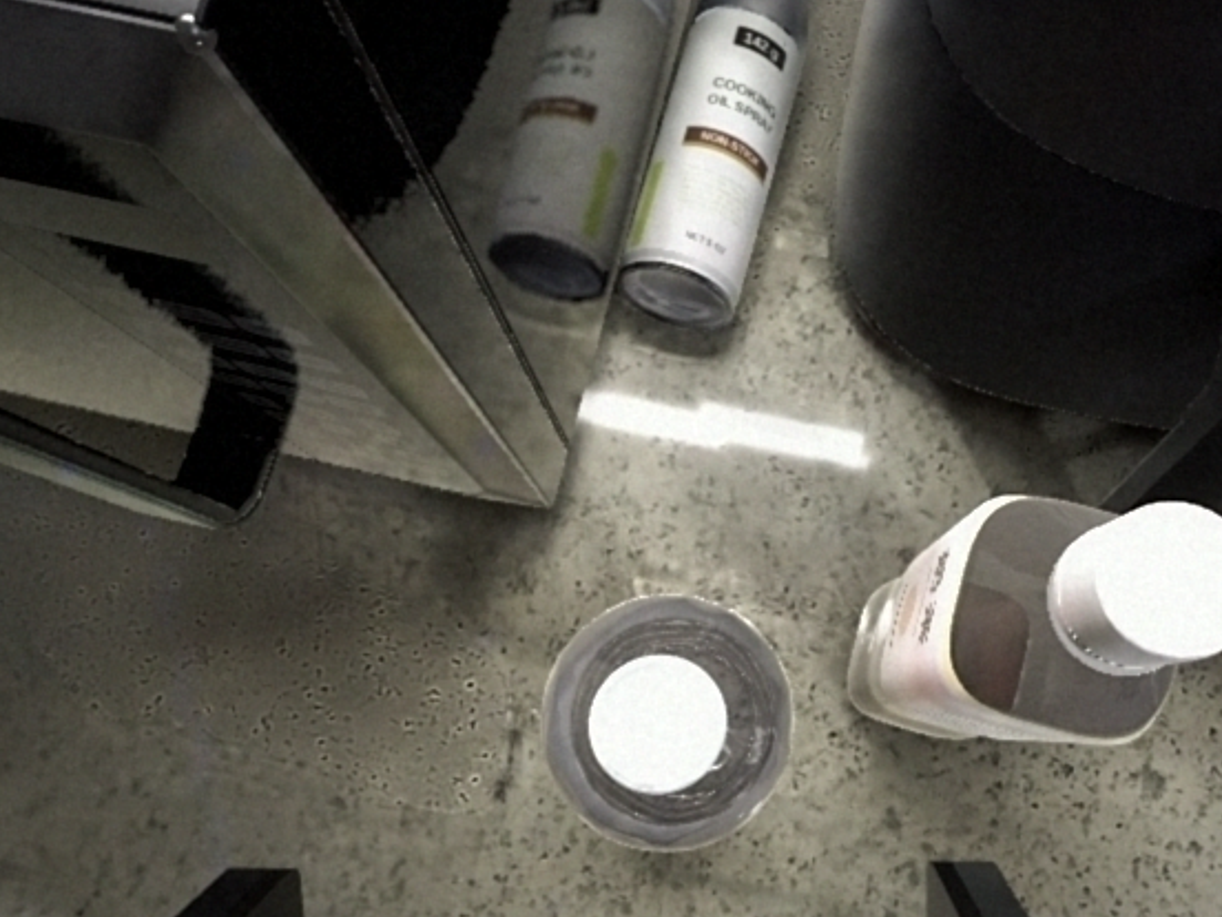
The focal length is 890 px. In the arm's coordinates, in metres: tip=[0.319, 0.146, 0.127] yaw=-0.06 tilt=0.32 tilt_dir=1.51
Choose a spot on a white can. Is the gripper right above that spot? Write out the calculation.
White can: pixel (749, 78)
Going straight down, the gripper lands at: (667, 820)
Gap right in the image ≈ 0.024 m
Gap up in the image ≈ 0.286 m
Image right, in the arm's axes = (cos(yaw), sin(yaw)) = (cos(-0.06), sin(-0.06)) = (0.998, -0.060)
Image up, in the arm's axes = (-sin(yaw), cos(yaw)) = (0.060, 0.998)
Move = gap right * image right + gap up * image up = 0.024 * (0.998, -0.060) + 0.286 * (0.060, 0.998) = (0.041, 0.284) m
New position = tip + move = (0.319, 0.146) + (0.041, 0.284) = (0.360, 0.430) m
Distance to move = sqrt(0.041^2 + 0.284^2) = 0.287 m
Lined up (within 0.02 m)? 0.287 >= 0.02, so no
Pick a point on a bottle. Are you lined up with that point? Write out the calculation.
Bottle: pixel (999, 661)
Going straight down, the gripper lands at: (667, 820)
Gap right in the image ≈ 0.077 m
Gap up in the image ≈ 0.037 m
Image right, in the arm's axes = (cos(yaw), sin(yaw)) = (cos(-0.06), sin(-0.06)) = (0.998, -0.060)
Image up, in the arm's axes = (-sin(yaw), cos(yaw)) = (0.060, 0.998)
Move = gap right * image right + gap up * image up = 0.077 * (0.998, -0.060) + 0.037 * (0.060, 0.998) = (0.079, 0.032) m
New position = tip + move = (0.319, 0.146) + (0.079, 0.032) = (0.398, 0.178) m
Distance to move = sqrt(0.079^2 + 0.032^2) = 0.085 m
Lined up (within 0.02 m)? 0.085 >= 0.02, so no
